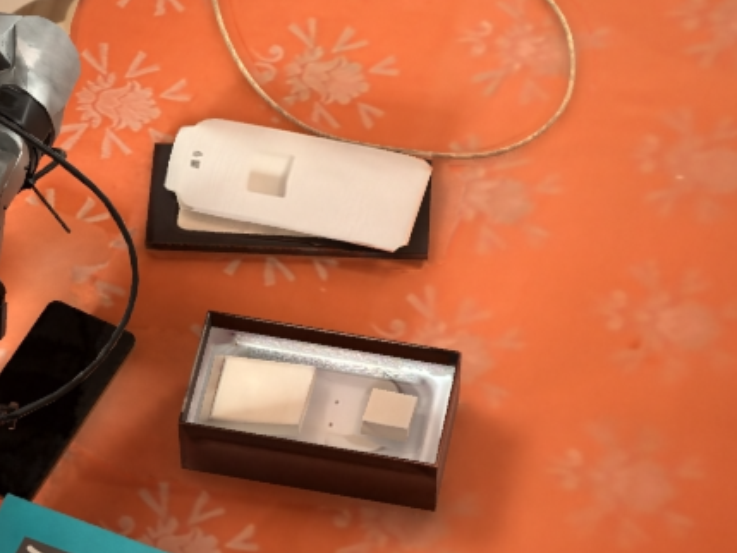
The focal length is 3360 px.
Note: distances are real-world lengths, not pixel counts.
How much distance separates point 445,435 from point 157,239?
284mm

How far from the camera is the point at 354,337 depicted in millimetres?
2342

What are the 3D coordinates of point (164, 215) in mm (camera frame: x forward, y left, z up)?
(2462, 150, 45)

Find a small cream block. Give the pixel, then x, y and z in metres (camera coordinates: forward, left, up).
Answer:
(385, 414), at (2.324, -0.012, -0.096)

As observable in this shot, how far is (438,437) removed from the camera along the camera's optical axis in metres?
2.32

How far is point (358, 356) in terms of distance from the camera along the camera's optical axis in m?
2.35

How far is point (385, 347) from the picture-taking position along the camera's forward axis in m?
2.35

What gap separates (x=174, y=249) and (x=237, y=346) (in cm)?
12.3

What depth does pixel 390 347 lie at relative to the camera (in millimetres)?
2344

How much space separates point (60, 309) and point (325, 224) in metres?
0.20

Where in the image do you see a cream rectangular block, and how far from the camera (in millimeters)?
[237,397], 2332 millimeters

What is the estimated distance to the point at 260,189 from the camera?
246.0 cm

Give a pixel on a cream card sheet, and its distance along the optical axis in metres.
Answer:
[193, 217], 2.460 metres

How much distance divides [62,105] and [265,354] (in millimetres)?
229

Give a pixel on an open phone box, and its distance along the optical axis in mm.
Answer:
[225,459], 2328 mm

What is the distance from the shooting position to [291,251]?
2.45 metres

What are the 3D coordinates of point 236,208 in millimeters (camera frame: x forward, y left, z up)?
(2455, 97, 50)

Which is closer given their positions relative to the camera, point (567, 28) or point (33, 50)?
point (33, 50)

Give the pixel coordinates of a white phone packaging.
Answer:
[237, 164]

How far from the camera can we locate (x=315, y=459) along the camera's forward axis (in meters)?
2.31

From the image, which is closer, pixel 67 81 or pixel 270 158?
pixel 67 81
